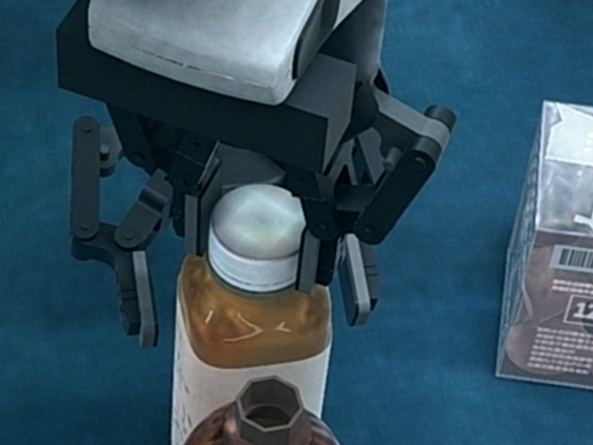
Input: Of the two, pixel (478, 226) and the clear box @ (586, 190), which is closest to the camera?
Output: The clear box @ (586, 190).
Input: Could you estimate how far pixel (247, 434) is from the camera? Roughly is fine.
Output: 0.67 metres.
Input: Tell me the distance from the viewpoint to pixel (273, 361). Roughly is fine.
Output: 0.76 metres.
